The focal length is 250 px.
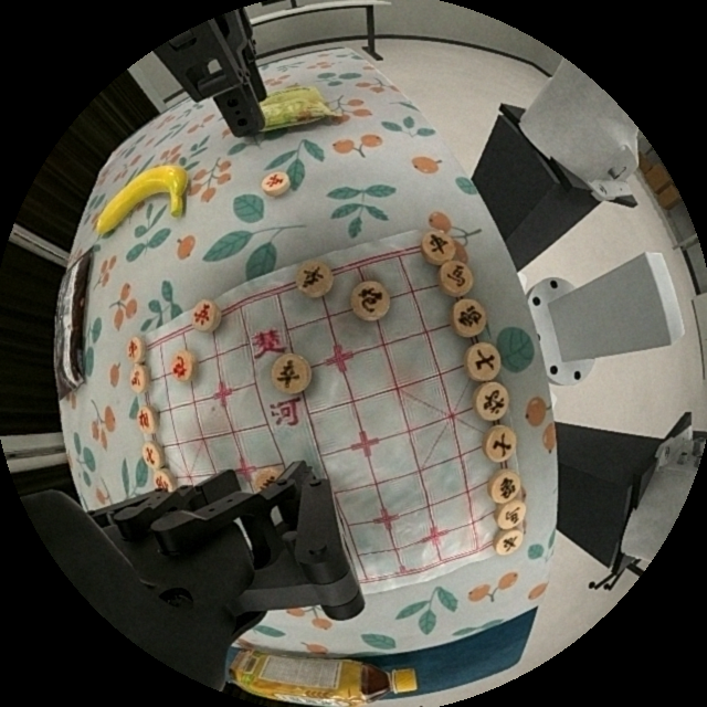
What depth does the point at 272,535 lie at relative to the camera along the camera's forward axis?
7.7 centimetres

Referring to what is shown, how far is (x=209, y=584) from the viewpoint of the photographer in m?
0.033

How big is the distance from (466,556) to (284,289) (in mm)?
246

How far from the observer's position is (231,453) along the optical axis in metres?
0.157

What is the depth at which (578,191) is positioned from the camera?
0.162m

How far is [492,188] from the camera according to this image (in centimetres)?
29.5

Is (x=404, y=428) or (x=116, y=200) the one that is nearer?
(x=404, y=428)

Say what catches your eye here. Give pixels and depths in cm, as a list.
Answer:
- red elephant chess disc (150, 413): 15.6 cm
- black general chess disc (485, 399): 14.1 cm
- green snack bag (277, 107): 17.0 cm
- yellow banana (169, 179): 17.1 cm
- dark brown snack packet (72, 335): 17.2 cm
- wooden xiangqi disc (288, 372): 15.1 cm

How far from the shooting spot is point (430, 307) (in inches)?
6.32

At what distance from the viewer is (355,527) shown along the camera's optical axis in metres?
0.147

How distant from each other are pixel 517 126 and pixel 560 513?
0.581 meters

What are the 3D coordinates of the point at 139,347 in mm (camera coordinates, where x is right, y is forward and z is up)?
(-187, 163, 5)

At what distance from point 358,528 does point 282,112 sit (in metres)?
0.392

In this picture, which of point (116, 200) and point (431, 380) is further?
point (116, 200)

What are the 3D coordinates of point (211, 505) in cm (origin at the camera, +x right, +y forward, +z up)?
(-5.2, 7.0, -5.6)

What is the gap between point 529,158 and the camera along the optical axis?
7.46 inches

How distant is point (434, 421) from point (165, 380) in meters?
0.212
